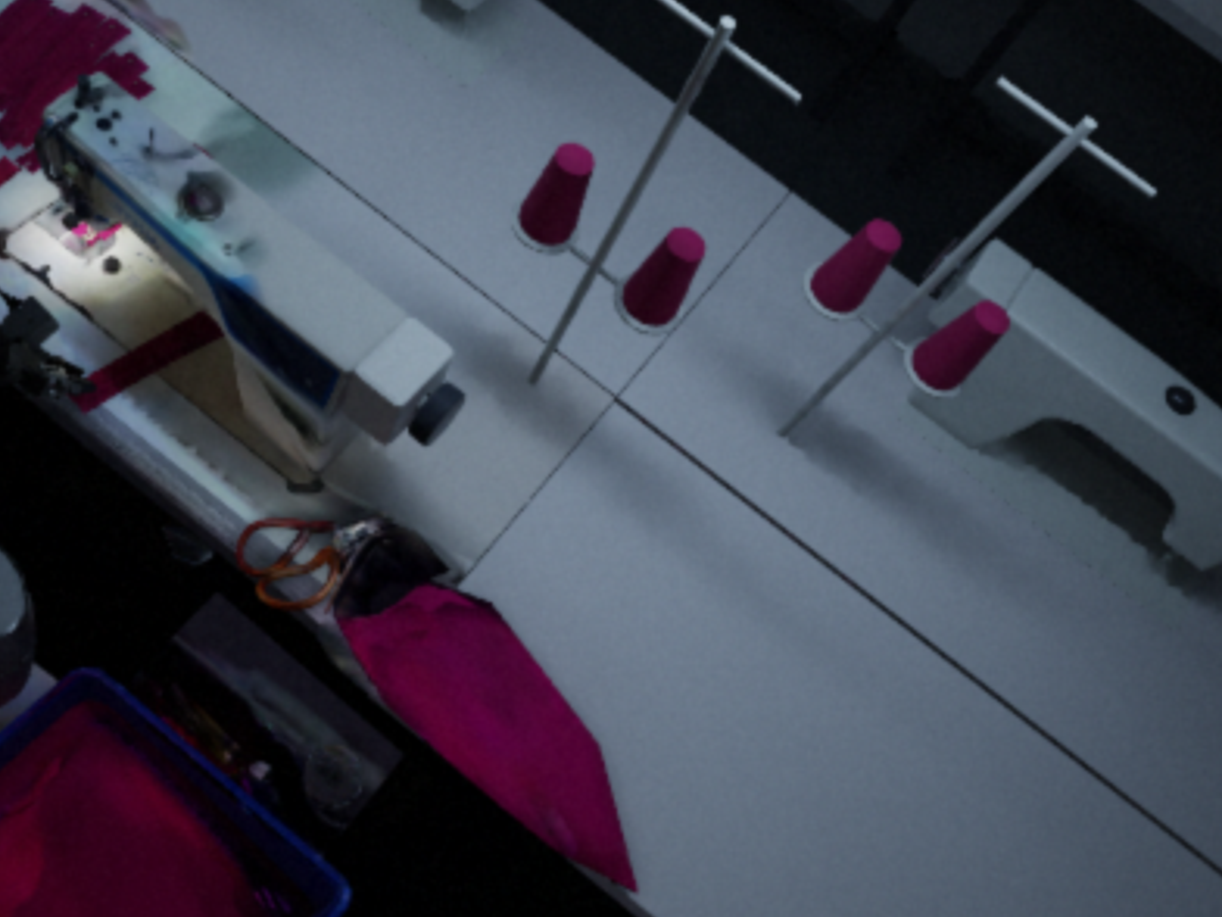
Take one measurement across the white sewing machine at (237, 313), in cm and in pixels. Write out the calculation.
True size ≈ 50.5 cm
Endpoints: (37, 156), (395, 438)
Size in pixels = √((395 − 37)² + (438 − 156)²) = 456 px
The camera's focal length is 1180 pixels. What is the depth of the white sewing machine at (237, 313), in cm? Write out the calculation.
Depth = focal length × true size / size in pixels = 1180 × 50.5 / 456 = 130.7 cm
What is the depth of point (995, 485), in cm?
169.8
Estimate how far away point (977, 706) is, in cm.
153.9
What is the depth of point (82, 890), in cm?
136.7
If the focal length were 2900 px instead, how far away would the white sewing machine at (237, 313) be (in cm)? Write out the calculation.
Depth = focal length × true size / size in pixels = 2900 × 50.5 / 456 = 321.2 cm
